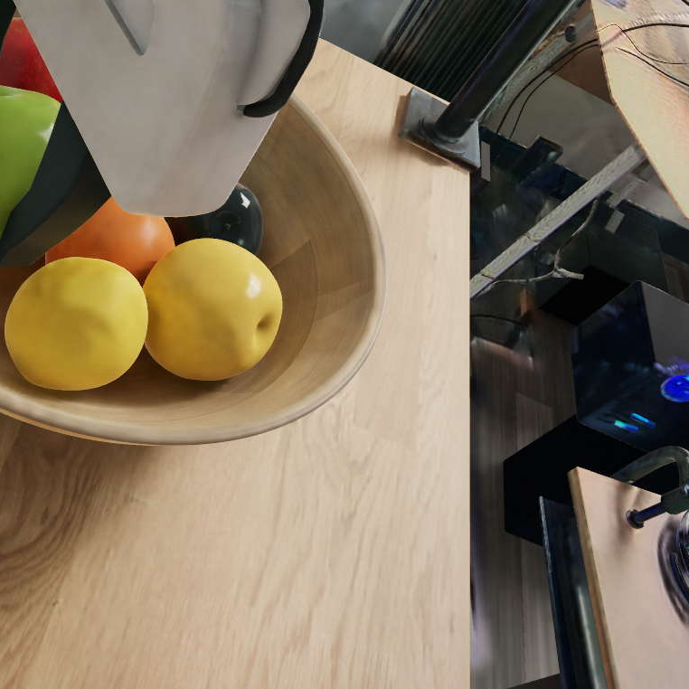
### Checking: how far is the yellow fruit near (228, 316) from my camera right now (cm)? Leave out the unit.
38.6

### What width must the gripper clear to close on the yellow lemon near (104, 330) (cm)? Leave out the unit.
7.0

### Compute the norm of the vector from the yellow fruit near (228, 316) to the yellow lemon near (104, 330). Measure in cm. Leave out the unit.
6.5

